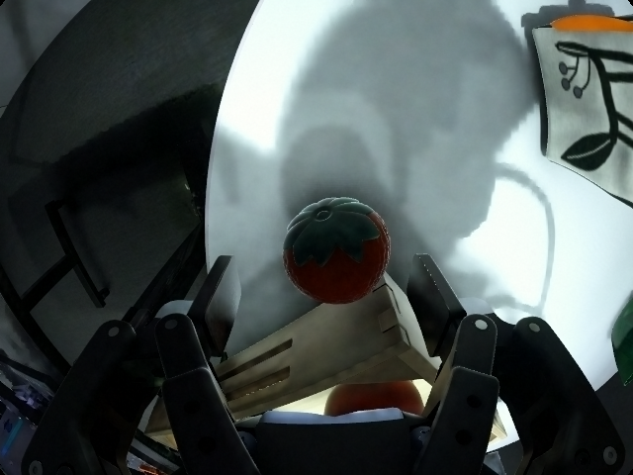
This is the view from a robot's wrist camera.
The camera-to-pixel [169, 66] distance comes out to 67.3 cm.
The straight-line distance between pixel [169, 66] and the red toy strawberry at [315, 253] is 94.4 cm.
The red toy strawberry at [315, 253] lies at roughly 9.4 cm from the camera.
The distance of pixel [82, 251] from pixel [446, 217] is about 154.9 cm.
